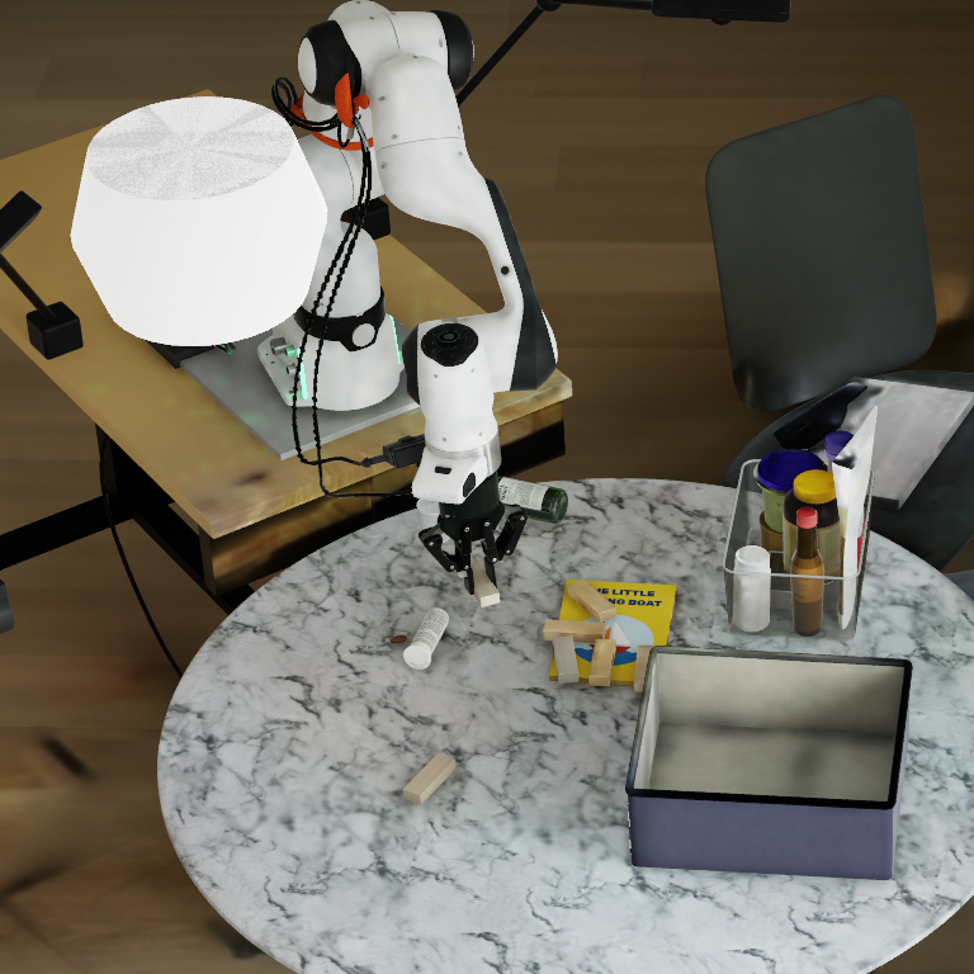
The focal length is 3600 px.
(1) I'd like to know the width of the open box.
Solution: 1.0 ft.
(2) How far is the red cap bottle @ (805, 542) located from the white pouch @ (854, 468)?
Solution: 0.4 ft.
